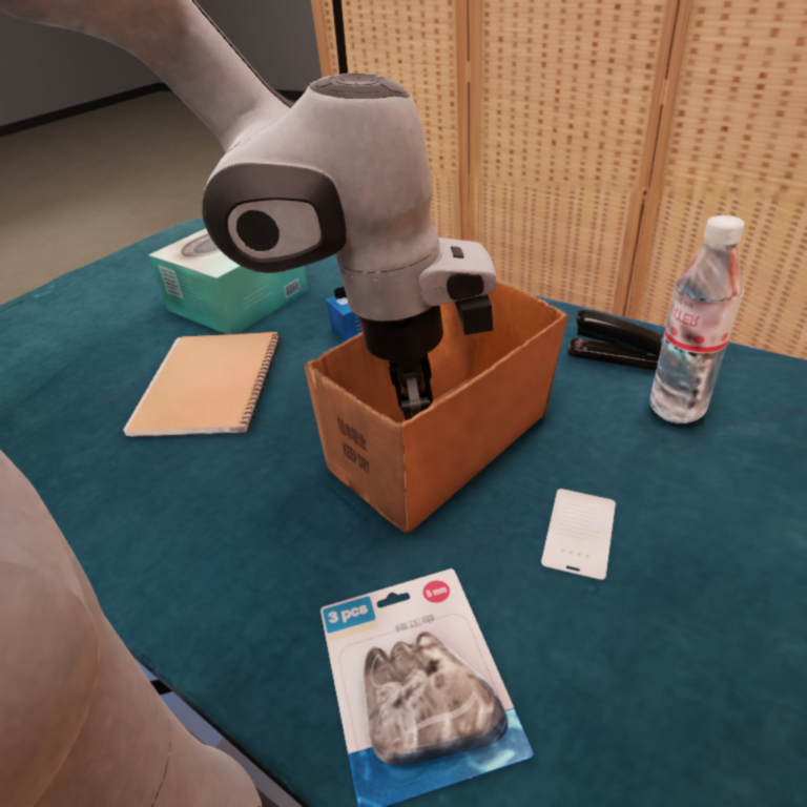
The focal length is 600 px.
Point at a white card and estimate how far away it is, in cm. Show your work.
Pixel: (590, 521)
Edge pixels: (549, 527), (610, 540)
Apparent size = sqrt((610 - 549)**2 + (540 - 527)**2) = 62 px
Real size ~ 5.6 cm
Distance = focal length * real size / apparent size = 600 * 5.6 / 62 = 54.2 cm
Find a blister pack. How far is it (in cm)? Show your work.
Pixel: (409, 684)
Edge pixels: (383, 589), (447, 785)
Apparent size = sqrt((447 - 383)**2 + (785 - 589)**2) = 206 px
Real size ~ 16.2 cm
Distance = focal length * real size / apparent size = 600 * 16.2 / 206 = 47.2 cm
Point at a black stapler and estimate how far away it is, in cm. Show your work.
Pixel: (643, 354)
Edge pixels: (611, 363), (621, 319)
Apparent size = sqrt((621 - 611)**2 + (363 - 319)**2) = 45 px
Real size ~ 5.7 cm
Distance = focal length * real size / apparent size = 600 * 5.7 / 45 = 76.0 cm
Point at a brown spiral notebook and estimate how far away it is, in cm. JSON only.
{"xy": [228, 370], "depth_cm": 82.1}
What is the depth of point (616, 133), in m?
1.286
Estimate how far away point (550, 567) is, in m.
0.546
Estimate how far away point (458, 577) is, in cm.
54.5
